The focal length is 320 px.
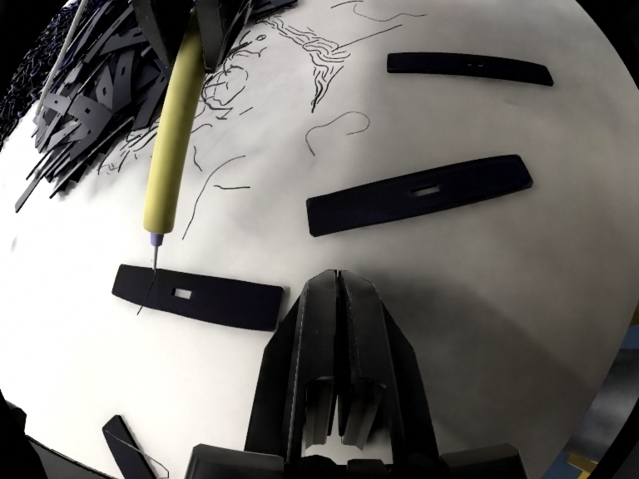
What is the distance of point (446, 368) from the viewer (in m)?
0.095

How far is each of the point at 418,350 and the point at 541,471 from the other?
0.220 feet

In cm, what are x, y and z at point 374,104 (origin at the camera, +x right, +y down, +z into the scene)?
(2.7, -6.6, 14.5)

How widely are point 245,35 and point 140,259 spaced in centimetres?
18.0

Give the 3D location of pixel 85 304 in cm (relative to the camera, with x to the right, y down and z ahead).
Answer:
(-13.1, 3.7, 14.3)

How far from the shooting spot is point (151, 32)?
2.96 inches

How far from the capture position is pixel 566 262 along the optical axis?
96 millimetres

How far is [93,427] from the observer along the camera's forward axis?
0.372 ft

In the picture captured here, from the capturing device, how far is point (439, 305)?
0.103 m

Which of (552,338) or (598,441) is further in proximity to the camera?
(598,441)

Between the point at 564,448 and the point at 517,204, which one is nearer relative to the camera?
the point at 517,204

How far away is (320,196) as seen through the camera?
0.421ft

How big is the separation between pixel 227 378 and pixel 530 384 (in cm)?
11.0

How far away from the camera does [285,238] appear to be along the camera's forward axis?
5.03 inches

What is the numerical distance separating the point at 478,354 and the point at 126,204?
19.0 centimetres

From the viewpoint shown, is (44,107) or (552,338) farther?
(44,107)

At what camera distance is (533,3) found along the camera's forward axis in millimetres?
159
